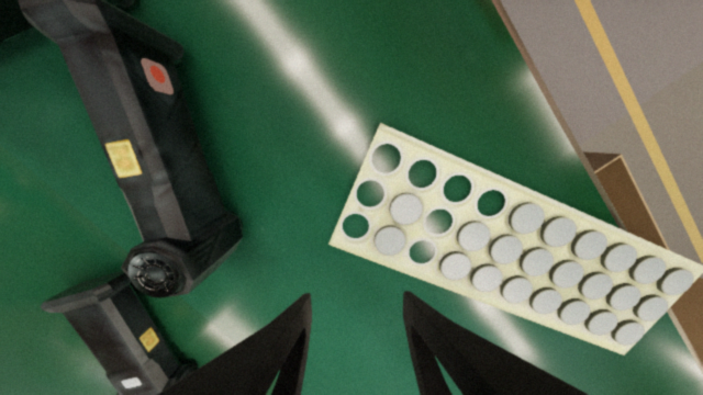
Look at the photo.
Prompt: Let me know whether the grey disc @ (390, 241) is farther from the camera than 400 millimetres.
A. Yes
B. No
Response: B. No

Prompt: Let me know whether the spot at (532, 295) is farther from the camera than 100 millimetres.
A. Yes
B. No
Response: A. Yes

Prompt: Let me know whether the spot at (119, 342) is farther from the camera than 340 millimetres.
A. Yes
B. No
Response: B. No

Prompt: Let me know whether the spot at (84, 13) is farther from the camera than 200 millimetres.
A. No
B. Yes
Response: A. No

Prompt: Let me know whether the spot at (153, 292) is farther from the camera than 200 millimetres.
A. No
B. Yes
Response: A. No

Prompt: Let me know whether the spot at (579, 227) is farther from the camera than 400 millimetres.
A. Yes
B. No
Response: B. No

